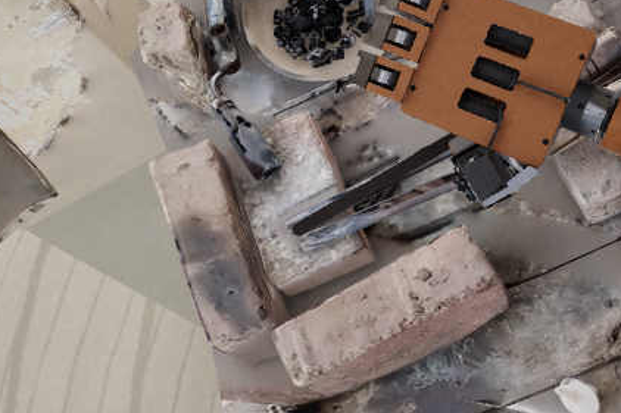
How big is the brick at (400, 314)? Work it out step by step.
Real size ≈ 21.8 cm
Endpoints: (291, 378), (491, 263)
Apparent size = √((491 - 291)² + (378 - 263)²) = 231 px
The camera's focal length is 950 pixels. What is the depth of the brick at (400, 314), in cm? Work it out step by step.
Depth = focal length · real size / apparent size = 950 · 21.8 / 231 = 89.7 cm
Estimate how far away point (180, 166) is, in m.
1.036
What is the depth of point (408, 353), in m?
0.946
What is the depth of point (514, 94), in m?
0.769
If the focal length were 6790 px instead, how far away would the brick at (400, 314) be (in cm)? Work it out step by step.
Depth = focal length · real size / apparent size = 6790 · 21.8 / 231 = 640.8 cm
